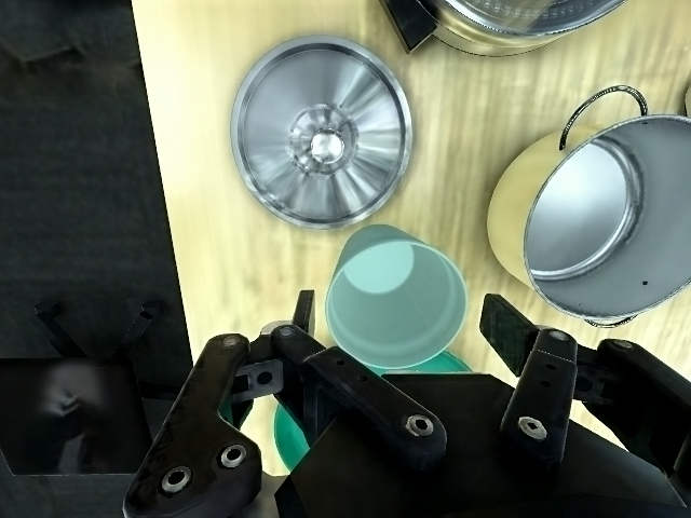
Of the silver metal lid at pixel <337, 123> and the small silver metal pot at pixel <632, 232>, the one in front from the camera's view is the silver metal lid.
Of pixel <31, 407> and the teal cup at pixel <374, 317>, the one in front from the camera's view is the teal cup at pixel <374, 317>.
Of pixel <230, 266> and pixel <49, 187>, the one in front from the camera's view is pixel <230, 266>.
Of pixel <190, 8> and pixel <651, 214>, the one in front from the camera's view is pixel <190, 8>.
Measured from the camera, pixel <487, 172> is 8.7 inches away.
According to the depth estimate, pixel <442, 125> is 8.3 inches from the camera.
